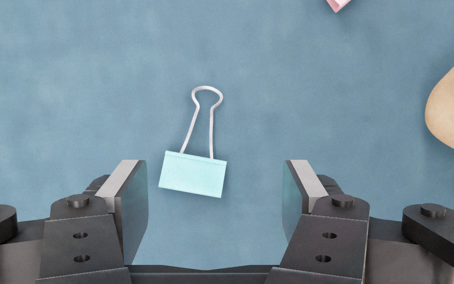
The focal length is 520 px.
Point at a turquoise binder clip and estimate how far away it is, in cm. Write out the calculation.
Position in the image: (204, 175)
Edges: (189, 192), (208, 86)
Size in pixels = sqrt((208 - 189)^2 + (192 - 86)^2) = 108 px
Real size ≈ 5.5 cm
Depth = focal length * real size / size in pixels = 520 * 5.5 / 108 = 26.5 cm
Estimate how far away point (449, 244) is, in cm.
9.7
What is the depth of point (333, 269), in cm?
7.6
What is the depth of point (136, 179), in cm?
14.4
